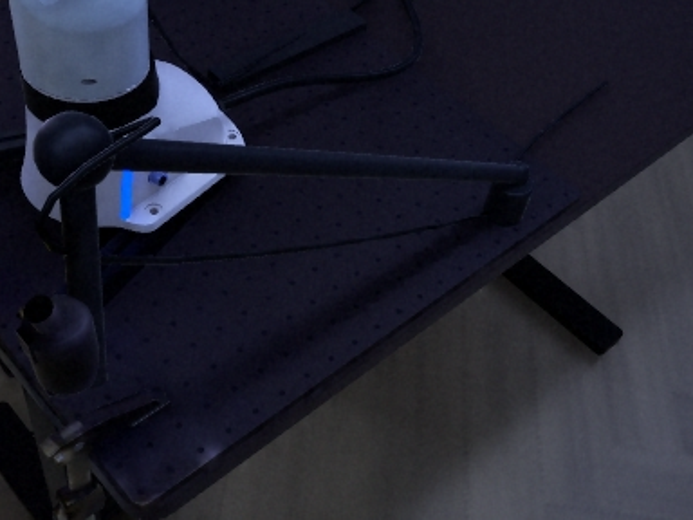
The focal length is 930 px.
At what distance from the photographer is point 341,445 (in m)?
1.68

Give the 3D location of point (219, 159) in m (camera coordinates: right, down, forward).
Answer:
(-0.078, -0.061, 0.568)

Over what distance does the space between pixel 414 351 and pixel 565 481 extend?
1.237 feet

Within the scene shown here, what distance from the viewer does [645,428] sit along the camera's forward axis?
5.886 ft

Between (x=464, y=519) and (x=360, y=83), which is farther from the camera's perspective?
(x=464, y=519)

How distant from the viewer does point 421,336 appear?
6.124 feet

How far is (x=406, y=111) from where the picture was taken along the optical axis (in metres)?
1.10

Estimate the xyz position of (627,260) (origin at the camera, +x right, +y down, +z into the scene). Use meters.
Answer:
(0.632, 0.002, 2.088)

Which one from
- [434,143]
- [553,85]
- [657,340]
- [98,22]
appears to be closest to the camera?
[98,22]

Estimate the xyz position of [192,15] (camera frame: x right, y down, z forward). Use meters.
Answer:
(-0.195, -0.309, 1.173)

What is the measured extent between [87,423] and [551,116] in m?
0.69

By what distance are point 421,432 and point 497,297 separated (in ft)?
1.27

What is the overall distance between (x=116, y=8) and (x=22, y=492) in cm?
101.7

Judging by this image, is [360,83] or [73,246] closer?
[73,246]

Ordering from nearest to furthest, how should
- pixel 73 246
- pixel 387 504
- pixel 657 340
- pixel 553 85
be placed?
pixel 73 246
pixel 553 85
pixel 387 504
pixel 657 340

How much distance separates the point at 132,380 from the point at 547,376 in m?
1.19

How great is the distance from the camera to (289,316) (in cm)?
88.4

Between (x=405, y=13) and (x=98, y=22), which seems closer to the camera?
(x=98, y=22)

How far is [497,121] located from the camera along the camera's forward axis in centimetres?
113.0

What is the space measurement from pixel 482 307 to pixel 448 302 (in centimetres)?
102.0

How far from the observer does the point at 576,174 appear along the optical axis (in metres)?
1.09

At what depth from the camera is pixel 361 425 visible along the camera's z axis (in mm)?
1713

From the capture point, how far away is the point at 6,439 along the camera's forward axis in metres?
1.56
